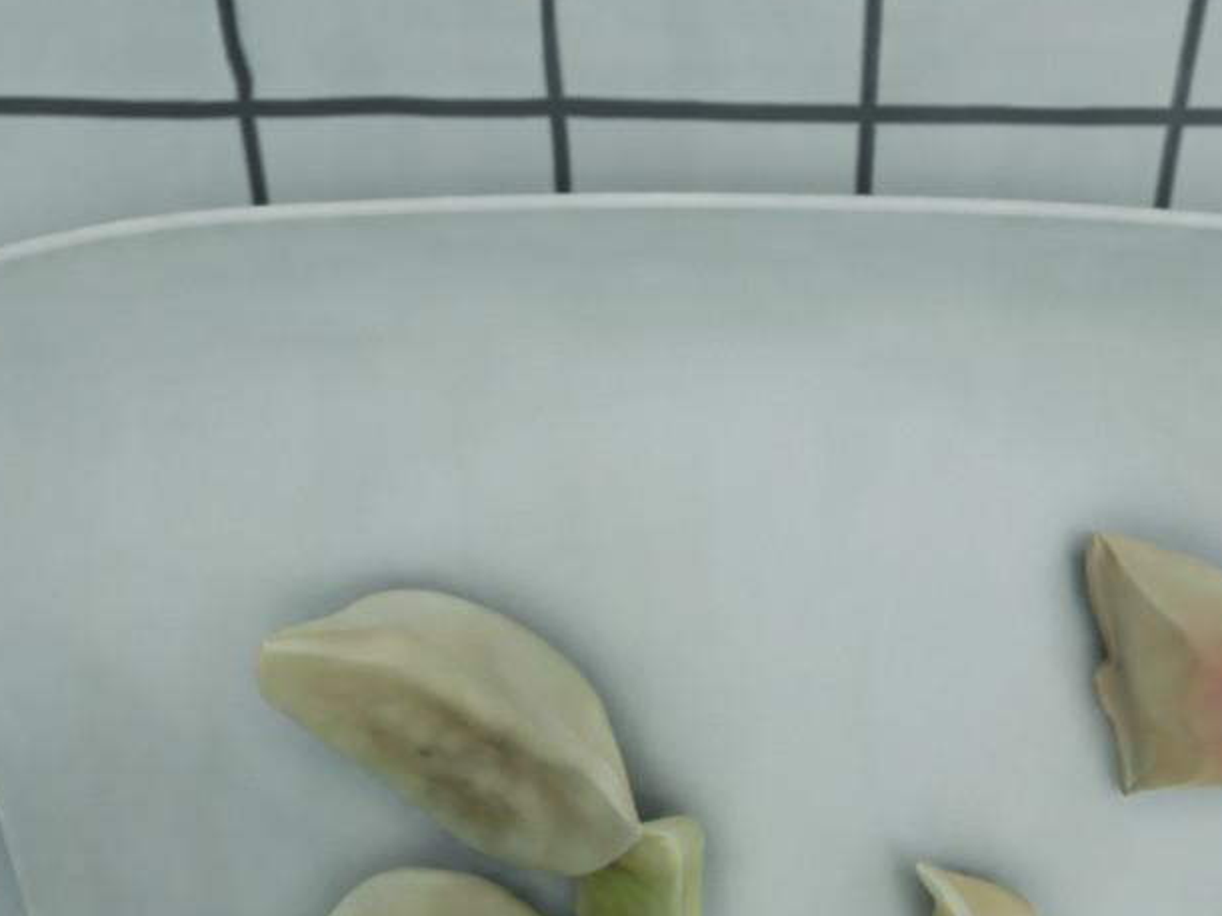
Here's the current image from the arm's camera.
Please tell me how long the beige dumpling at x=361, y=669 is. Tell me briefly.
Answer: 0.053 m.
Ignore everything else; how wide is the beige dumpling at x=361, y=669? Tell me briefly.
Answer: About 0.033 m, judging by the image.
I want to know how far the small green dumpling at x=621, y=915 is from the camera. Tell me briefly.
Answer: About 0.115 m.
